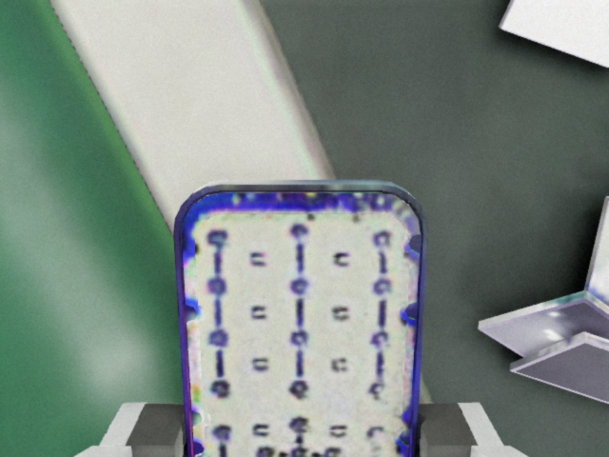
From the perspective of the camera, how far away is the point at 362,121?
0.510ft

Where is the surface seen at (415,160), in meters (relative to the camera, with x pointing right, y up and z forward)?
(0.031, 0.019, 0.158)

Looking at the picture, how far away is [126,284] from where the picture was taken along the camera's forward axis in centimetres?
17.0

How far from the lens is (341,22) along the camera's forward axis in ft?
0.489

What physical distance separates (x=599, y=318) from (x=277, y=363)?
0.273 ft

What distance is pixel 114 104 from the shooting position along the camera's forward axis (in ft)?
0.502

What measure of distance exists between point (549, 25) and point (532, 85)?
17mm

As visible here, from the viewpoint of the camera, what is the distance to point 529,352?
163 millimetres

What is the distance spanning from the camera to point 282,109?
15.4cm

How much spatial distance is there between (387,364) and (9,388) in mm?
131

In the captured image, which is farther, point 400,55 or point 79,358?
point 79,358

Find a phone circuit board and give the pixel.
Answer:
[337,383]

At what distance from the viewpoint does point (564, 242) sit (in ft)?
0.541

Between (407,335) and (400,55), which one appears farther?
(400,55)

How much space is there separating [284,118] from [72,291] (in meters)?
0.084

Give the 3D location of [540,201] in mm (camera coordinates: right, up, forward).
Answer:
(68, 8, 162)

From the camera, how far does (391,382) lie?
0.114 metres

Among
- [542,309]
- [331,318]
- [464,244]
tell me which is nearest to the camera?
[331,318]
